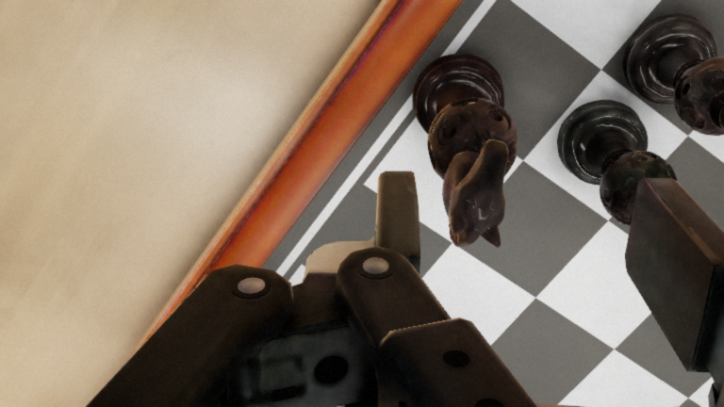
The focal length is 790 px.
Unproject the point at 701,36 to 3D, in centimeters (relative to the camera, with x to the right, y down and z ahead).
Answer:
(10.5, -5.2, 24.5)

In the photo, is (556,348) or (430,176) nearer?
(430,176)

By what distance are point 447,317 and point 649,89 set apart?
0.174 m

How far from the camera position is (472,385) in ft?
0.285

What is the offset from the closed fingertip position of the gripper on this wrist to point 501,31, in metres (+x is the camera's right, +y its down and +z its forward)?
(0.012, -0.057, 0.089)

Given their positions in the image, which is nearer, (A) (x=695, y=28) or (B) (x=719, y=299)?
(B) (x=719, y=299)

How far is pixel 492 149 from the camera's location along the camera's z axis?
18.6 cm

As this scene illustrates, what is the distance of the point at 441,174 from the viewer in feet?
0.719

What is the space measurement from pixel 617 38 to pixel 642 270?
122mm

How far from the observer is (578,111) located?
10.38 inches

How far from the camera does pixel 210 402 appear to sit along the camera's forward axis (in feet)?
0.316

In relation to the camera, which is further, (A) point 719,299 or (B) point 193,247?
(B) point 193,247

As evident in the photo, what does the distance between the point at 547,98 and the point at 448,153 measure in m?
0.068

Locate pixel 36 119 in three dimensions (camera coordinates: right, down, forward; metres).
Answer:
(-0.120, -0.031, 0.292)

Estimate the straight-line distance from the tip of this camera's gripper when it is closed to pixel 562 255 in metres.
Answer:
0.130

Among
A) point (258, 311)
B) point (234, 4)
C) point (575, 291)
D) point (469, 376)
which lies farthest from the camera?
point (575, 291)

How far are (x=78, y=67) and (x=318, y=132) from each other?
9.0cm

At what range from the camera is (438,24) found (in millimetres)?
255

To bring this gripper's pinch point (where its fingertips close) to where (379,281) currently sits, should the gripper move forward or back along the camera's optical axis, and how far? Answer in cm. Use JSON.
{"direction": "back", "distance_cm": 5.1}

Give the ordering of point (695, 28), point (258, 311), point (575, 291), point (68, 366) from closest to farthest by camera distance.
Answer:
1. point (258, 311)
2. point (695, 28)
3. point (575, 291)
4. point (68, 366)

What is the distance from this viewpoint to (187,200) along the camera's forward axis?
0.304 m

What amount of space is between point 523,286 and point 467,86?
8.6cm

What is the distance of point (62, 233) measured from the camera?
1.021ft

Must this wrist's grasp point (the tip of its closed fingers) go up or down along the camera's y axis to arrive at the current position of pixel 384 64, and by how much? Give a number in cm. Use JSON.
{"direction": "up", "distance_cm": 4.7}

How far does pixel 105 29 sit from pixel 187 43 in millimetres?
29

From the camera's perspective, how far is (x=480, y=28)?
25.5 centimetres

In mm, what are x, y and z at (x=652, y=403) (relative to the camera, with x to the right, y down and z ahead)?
(116, 80, 315)
